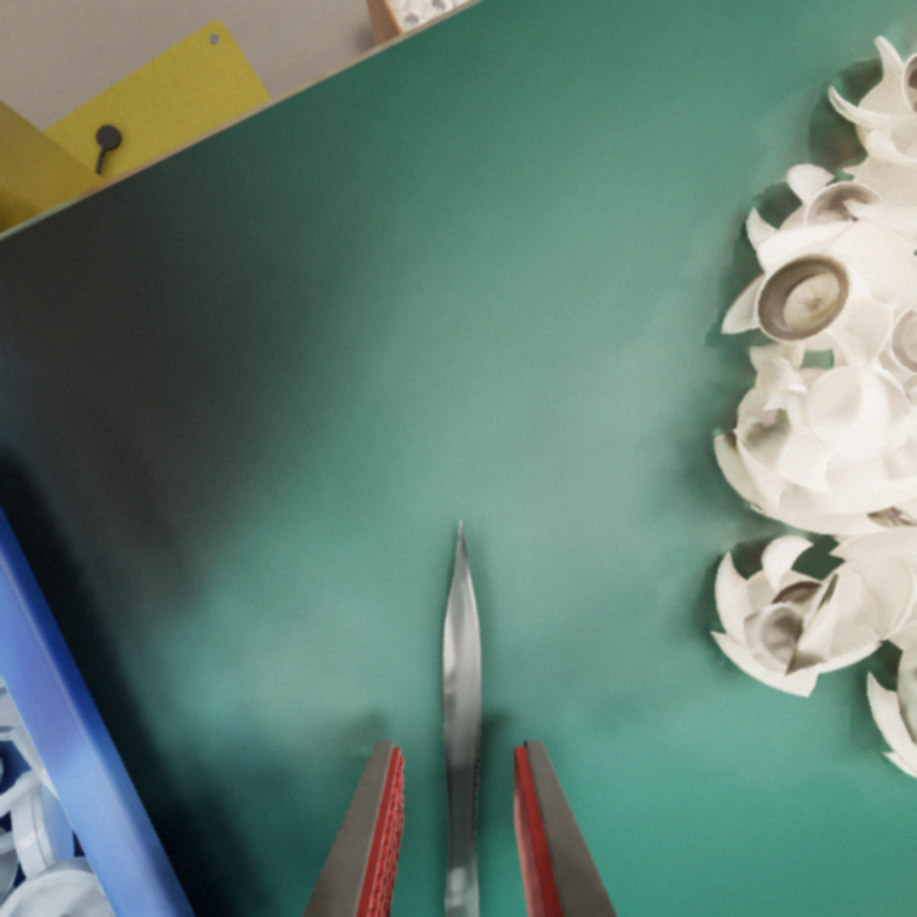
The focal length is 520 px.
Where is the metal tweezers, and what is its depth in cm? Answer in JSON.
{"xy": [456, 714], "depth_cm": 16.5}
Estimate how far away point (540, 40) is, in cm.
16.7
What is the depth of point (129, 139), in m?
0.62
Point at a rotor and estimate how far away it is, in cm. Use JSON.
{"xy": [821, 442], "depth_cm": 12.5}
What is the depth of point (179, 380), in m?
0.17
